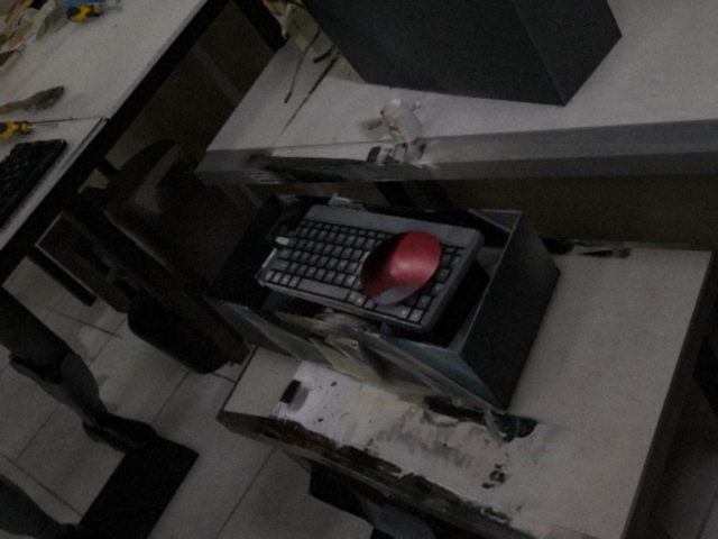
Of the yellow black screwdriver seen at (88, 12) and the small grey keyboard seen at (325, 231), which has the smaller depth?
The small grey keyboard.
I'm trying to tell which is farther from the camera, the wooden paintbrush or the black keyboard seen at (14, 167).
The wooden paintbrush.
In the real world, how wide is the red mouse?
10.0 cm.
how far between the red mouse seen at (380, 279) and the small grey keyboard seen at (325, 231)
16.9 cm.
